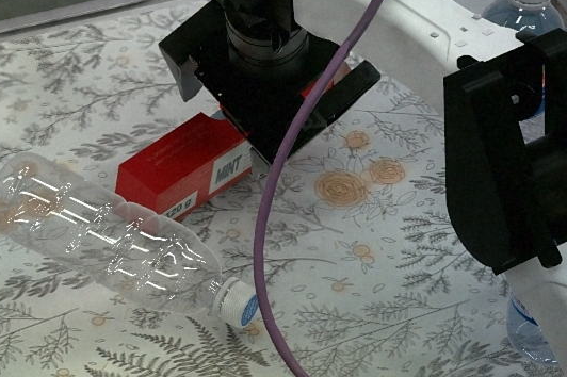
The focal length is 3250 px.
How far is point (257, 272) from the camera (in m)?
1.98
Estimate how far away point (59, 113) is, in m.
2.46
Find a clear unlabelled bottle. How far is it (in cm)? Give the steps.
Location: (148, 257)
Endpoints: (92, 278), (130, 202)
Apparent span = √((130 - 92)² + (278 - 202)²) = 85 px
Actual span ≈ 6.0 cm
Depth = focal length · actual span / apparent span = 3250 · 6.0 / 85 = 229.4 cm
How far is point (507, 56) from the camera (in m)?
2.01
